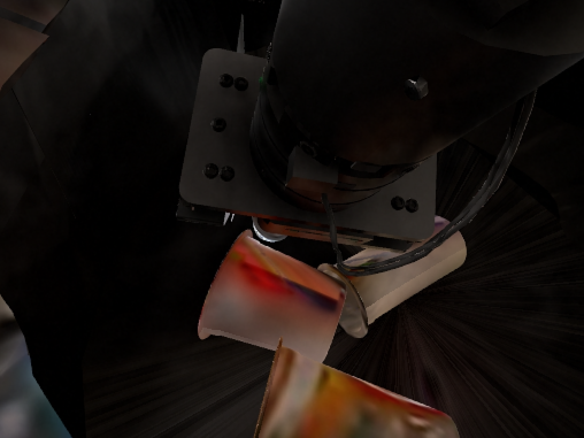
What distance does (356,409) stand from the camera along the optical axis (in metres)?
0.161

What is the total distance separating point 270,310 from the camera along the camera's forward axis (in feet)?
0.623

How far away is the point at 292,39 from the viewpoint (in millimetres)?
83

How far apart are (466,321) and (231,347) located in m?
0.139

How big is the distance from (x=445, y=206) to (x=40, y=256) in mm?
266

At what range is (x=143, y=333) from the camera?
8.92 inches

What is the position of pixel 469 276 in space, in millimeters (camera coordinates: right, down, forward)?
(116, 38, 266)

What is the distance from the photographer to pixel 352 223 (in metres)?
0.158

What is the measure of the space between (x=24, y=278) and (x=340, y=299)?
13.8 centimetres

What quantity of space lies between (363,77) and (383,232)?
9.6 centimetres

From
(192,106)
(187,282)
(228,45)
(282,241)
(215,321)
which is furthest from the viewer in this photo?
(228,45)

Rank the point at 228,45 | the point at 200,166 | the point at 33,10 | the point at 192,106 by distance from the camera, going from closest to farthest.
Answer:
1. the point at 33,10
2. the point at 200,166
3. the point at 192,106
4. the point at 228,45

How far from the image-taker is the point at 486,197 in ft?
0.272

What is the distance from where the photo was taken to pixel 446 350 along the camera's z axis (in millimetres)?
230

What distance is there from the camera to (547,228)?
0.300m

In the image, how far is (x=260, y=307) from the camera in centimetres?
19.0

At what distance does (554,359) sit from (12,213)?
27.9 cm

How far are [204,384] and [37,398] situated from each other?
15.0 cm

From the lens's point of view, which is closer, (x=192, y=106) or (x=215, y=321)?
(x=215, y=321)

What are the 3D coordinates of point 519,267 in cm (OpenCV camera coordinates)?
(15.2, 3.2, 27.3)

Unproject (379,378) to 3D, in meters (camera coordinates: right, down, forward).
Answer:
(0.047, 0.085, 0.217)

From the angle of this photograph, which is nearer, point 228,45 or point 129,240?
point 129,240

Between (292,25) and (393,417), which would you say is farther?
(393,417)
